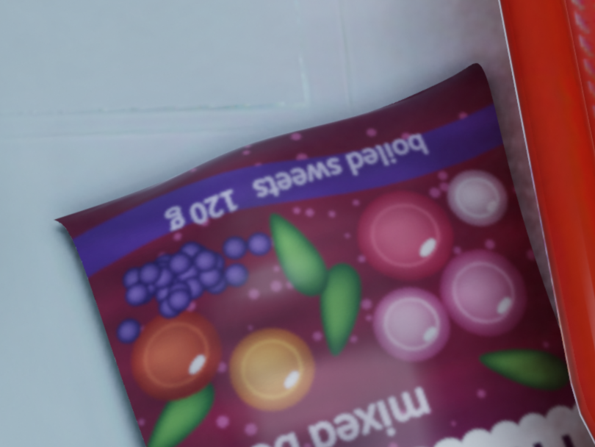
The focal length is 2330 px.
Q: Estimate depth: point (568,320).
A: 58.7 cm
B: 114.5 cm
C: 30.1 cm
D: 223.2 cm
A: A: 58.7 cm
Q: Guess how far point (222,201) is from the lens.
A: 8.3 cm
B: 33.6 cm
C: 16.7 cm
D: 67.9 cm
A: D: 67.9 cm
Q: Where along the depth axis is point (274,375), counting from the camera?
A: 32.4 cm
B: 66.2 cm
C: 15.9 cm
A: B: 66.2 cm
Q: I want to know how far point (454,179) is from the camera.
A: 184.4 cm
B: 68.8 cm
C: 301.9 cm
D: 112.6 cm
A: B: 68.8 cm
Q: Compute the depth of point (127,265) in camera coordinates.
A: 140.7 cm
B: 68.3 cm
C: 47.6 cm
D: 98.1 cm
A: B: 68.3 cm
Q: Looking at this photo, what's the depth of point (384,278)?
A: 125.6 cm
B: 440.7 cm
C: 67.1 cm
D: 235.3 cm
A: C: 67.1 cm
